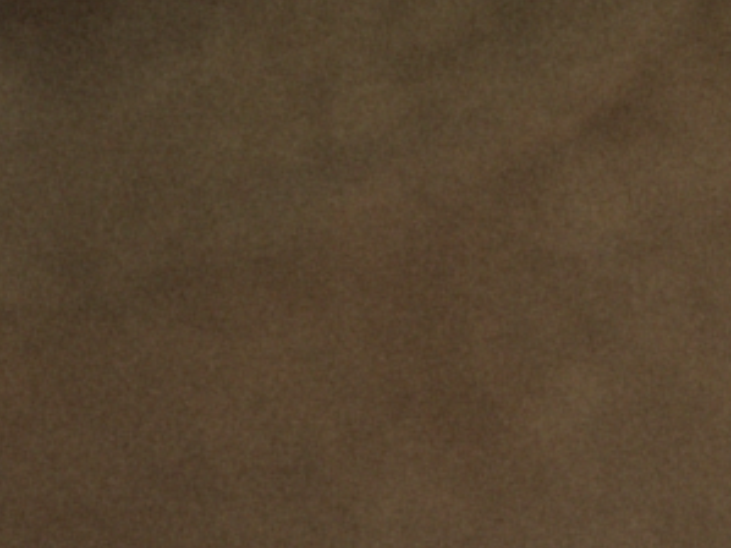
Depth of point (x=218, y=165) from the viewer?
13.9 cm
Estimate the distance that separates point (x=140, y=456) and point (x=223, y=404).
1.6 cm
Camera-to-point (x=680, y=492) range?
13.3 cm
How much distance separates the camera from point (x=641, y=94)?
13.0 cm
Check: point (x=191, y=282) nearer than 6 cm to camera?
no
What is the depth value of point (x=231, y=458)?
14.5 cm
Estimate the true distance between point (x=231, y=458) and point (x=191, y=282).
2.9 cm
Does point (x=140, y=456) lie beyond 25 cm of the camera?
no
